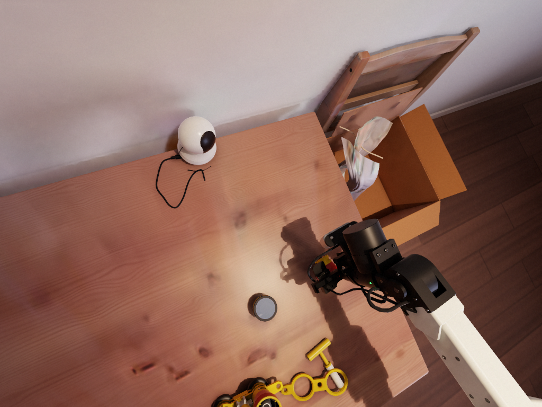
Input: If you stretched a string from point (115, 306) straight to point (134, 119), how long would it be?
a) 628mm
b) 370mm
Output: b
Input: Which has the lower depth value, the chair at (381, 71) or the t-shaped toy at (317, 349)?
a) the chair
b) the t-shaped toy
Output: b
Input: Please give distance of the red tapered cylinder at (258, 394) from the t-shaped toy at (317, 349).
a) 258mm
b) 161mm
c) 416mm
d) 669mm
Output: b
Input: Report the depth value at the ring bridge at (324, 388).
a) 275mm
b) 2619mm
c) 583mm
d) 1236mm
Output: c
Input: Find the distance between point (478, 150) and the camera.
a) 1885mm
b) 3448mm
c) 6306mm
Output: a
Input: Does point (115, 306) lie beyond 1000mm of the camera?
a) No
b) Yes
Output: a
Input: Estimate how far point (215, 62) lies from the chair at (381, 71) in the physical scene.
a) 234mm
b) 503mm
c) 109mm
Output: b
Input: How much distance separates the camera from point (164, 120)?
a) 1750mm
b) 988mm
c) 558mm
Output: c
